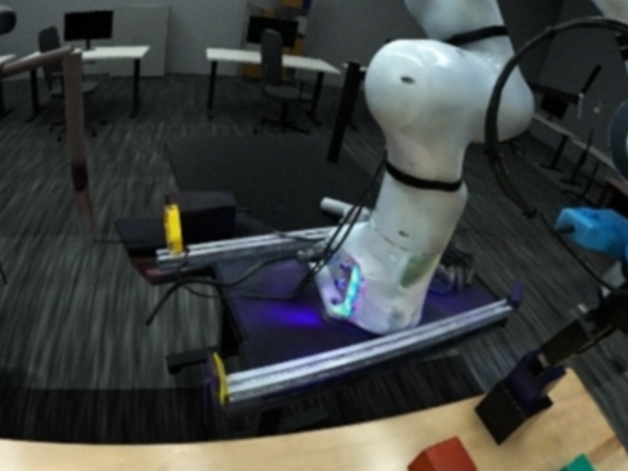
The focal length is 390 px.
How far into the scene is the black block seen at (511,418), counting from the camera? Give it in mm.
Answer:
406 mm
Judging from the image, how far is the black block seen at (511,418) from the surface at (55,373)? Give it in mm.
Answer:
1681 mm
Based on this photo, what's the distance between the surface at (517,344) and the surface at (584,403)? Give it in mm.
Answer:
1782 mm
